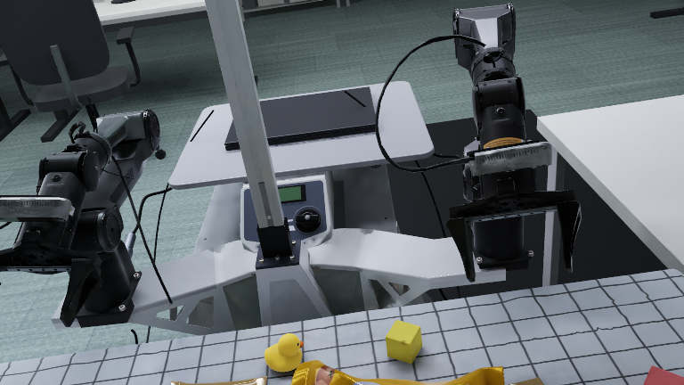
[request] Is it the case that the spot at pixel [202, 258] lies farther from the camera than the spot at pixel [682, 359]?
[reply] yes
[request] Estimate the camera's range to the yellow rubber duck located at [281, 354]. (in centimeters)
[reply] 77.0 centimetres
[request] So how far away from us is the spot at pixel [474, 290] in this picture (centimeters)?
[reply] 203.2 centimetres
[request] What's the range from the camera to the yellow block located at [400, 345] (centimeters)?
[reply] 74.8 centimetres
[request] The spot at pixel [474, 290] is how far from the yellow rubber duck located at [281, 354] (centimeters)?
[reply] 137.6 centimetres
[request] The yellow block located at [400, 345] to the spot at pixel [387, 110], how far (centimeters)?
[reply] 68.4 centimetres
